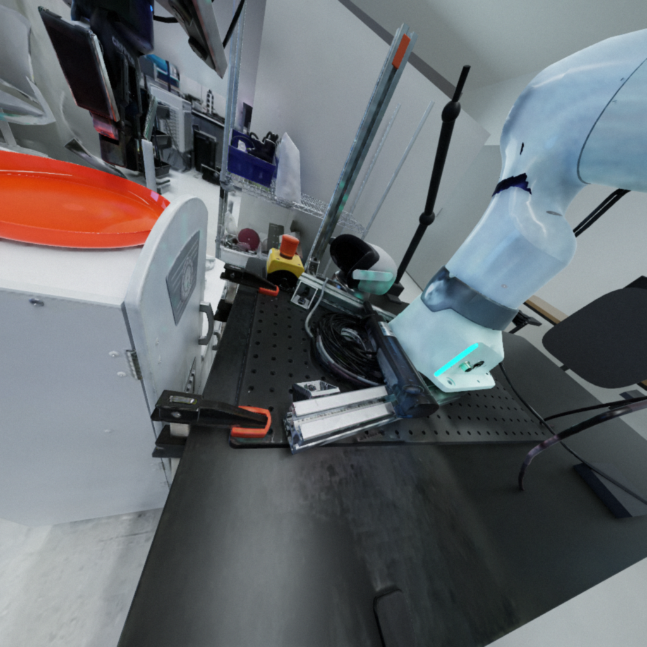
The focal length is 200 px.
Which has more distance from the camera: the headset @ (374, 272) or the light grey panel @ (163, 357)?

headset

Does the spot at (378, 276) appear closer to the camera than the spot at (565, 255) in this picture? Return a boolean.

False

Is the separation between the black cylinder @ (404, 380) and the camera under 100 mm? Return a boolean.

False

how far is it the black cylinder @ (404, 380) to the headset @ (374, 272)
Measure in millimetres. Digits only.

242

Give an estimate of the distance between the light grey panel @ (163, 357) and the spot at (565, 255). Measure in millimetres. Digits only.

467

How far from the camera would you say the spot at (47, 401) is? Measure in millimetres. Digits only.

213

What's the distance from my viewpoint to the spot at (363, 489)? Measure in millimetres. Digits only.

230

